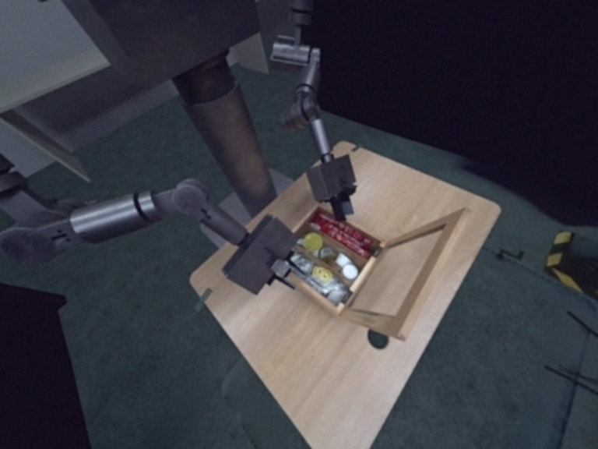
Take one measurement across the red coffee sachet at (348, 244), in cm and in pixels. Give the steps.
Real size ≈ 14.1 cm
Opposite edges: (323, 227), (366, 256)
Size in the image = √((366 - 323)² + (256 - 227)²) = 52 px
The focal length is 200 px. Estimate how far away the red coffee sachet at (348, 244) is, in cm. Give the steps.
Distance = focal length · real size / size in the image = 200 · 14.1 / 52 = 54.2 cm
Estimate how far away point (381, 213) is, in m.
0.65
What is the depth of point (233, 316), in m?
0.54
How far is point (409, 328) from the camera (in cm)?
24.0
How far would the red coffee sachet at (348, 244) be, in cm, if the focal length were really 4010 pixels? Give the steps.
Distance = focal length · real size / size in the image = 4010 · 14.1 / 52 = 1087.3 cm
